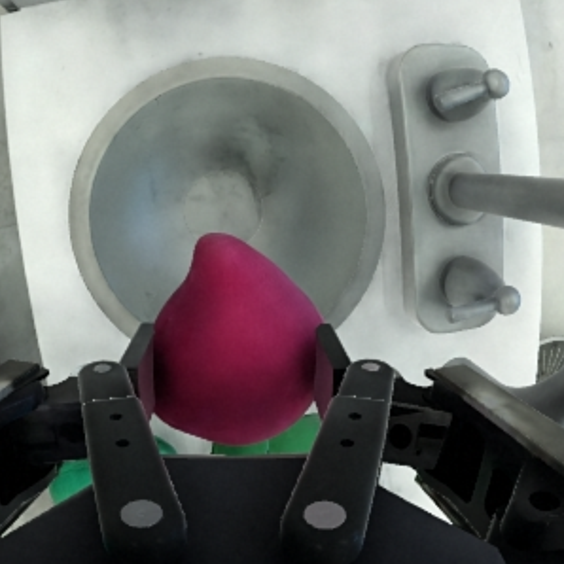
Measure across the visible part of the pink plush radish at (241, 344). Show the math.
Actual size ≈ 4.8 cm
Edge pixels: (153, 341), (315, 347)
Apparent size = √((315 − 153)² + (347 − 341)²) = 162 px
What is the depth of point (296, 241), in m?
0.317
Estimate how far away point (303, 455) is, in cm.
9.2
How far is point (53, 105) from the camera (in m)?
0.247
